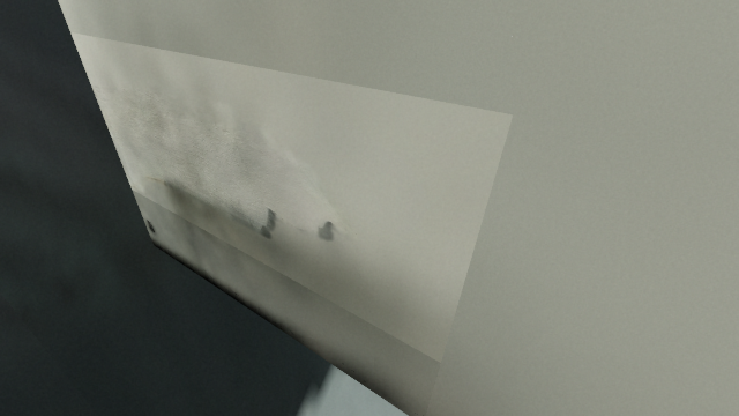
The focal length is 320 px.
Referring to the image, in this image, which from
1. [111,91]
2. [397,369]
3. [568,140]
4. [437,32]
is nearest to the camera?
[568,140]

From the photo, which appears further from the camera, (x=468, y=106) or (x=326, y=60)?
(x=326, y=60)

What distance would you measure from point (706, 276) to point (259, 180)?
1.375 meters

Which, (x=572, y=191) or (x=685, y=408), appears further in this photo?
(x=685, y=408)

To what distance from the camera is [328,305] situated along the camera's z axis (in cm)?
147.2

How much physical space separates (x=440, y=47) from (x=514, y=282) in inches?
25.65

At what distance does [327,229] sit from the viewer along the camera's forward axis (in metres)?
1.239

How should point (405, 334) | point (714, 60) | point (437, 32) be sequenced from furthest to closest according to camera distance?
point (405, 334), point (437, 32), point (714, 60)

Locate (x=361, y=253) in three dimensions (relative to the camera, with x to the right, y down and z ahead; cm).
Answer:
(-2.8, 17.1, 119.1)

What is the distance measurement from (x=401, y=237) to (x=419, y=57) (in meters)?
0.543

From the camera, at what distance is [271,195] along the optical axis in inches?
52.82

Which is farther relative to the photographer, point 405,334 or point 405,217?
point 405,334

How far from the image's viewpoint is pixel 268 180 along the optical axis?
4.297 feet

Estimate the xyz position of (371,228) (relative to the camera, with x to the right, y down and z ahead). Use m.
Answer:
(0.006, 0.071, 1.108)

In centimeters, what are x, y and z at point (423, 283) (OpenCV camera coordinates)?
(18.4, 26.0, 108.8)

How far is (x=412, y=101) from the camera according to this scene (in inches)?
32.59

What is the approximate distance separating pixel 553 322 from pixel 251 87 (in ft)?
4.015

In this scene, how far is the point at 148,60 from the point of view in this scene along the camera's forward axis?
140.6 centimetres

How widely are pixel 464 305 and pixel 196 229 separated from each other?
160.7 cm

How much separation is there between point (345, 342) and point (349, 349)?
0.043 meters

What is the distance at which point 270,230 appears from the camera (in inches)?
57.56

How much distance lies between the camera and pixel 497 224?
2.786 feet

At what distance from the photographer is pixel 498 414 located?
3.826 feet
